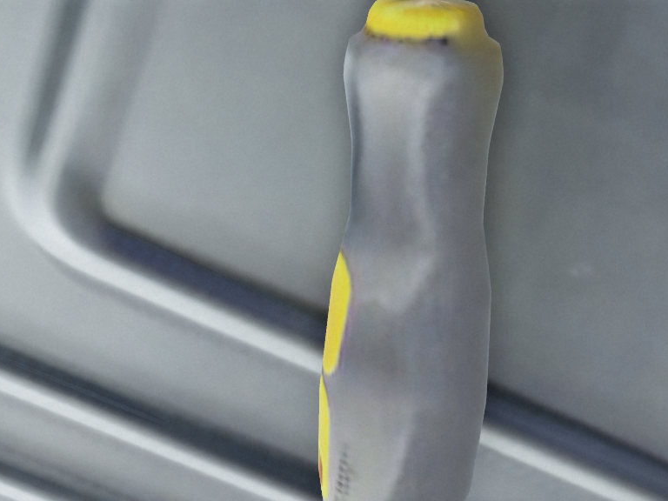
**Question:** At what distance from the camera does the spot at pixel <367, 391> appear? (Unit: cm) No need to be exact. Spell it out.
**Answer:** fourteen centimetres

**Question:** At what distance from the camera does the grey yellow screwdriver near <396, 406> appear? (Unit: cm) No need to be exact. Spell it out.
**Answer:** fourteen centimetres

**Question:** At what distance from the camera does the spot at pixel <184, 158> appear? (Unit: cm) No need to be exact. Spell it out.
**Answer:** fifteen centimetres

**Question:** At what distance from the camera does the spot at pixel <561, 491> appear? (Unit: cm) No need to be exact. Spell it out.
**Answer:** eighteen centimetres

